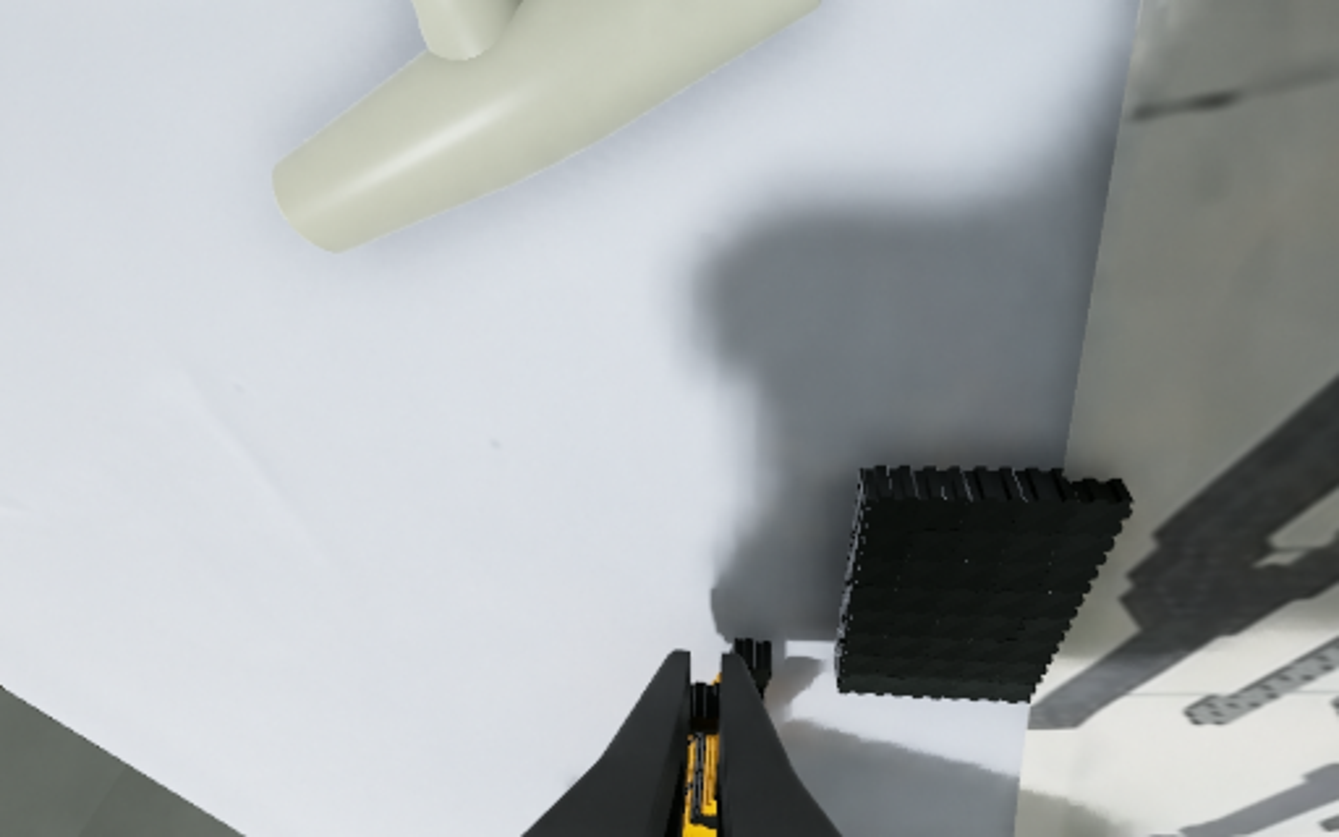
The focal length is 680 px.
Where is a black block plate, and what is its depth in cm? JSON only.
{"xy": [942, 571], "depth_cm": 9.5}
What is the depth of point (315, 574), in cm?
12.2
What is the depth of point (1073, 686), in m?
0.118
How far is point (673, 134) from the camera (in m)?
0.065
